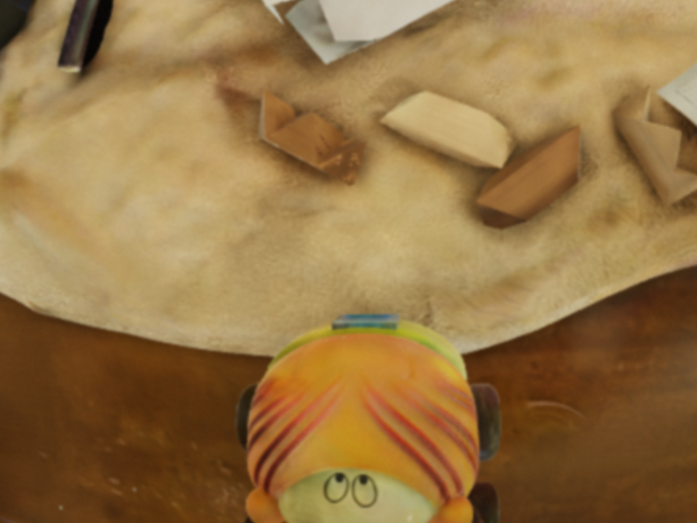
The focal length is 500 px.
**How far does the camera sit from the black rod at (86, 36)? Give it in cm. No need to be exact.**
Approximately 27 cm.

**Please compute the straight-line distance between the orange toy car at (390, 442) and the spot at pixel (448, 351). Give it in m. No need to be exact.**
Approximately 0.04 m.

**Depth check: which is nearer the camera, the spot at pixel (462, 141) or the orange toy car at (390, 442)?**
The orange toy car at (390, 442).

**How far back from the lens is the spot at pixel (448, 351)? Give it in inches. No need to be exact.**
Approximately 7 in.

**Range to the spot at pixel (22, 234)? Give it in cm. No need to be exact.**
Approximately 30 cm.

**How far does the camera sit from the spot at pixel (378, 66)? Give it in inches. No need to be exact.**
Approximately 10 in.

